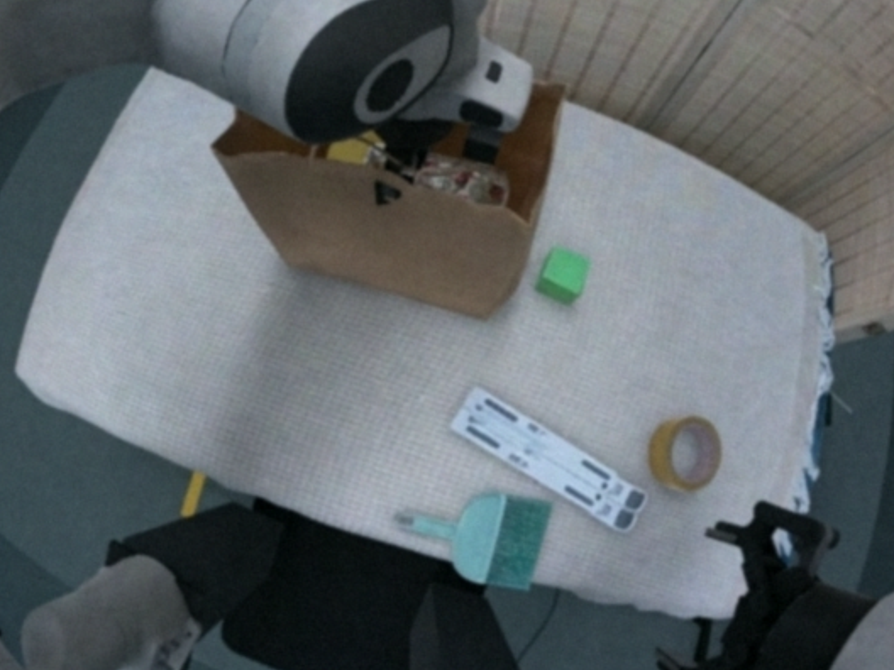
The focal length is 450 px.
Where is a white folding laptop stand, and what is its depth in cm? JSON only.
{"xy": [598, 479], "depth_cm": 54.9}
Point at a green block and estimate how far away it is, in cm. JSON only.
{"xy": [573, 268], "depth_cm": 54.3}
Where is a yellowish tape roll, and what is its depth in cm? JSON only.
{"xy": [664, 474], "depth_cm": 53.4}
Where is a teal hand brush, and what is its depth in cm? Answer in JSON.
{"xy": [476, 543], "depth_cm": 54.1}
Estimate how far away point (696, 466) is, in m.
0.565
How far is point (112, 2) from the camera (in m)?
0.119
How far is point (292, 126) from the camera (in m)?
0.181
